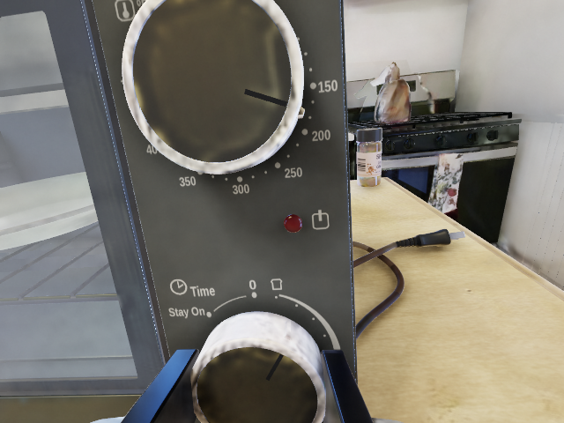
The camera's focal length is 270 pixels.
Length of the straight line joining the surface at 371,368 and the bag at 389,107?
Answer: 55.7 inches
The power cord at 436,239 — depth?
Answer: 10.4 inches
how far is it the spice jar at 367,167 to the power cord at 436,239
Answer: 9.6 inches
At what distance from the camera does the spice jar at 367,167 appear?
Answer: 19.0 inches
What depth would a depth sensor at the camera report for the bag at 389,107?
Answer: 52.5 inches
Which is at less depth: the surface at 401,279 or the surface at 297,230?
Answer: The surface at 297,230
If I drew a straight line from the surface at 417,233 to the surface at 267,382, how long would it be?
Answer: 11.3 inches
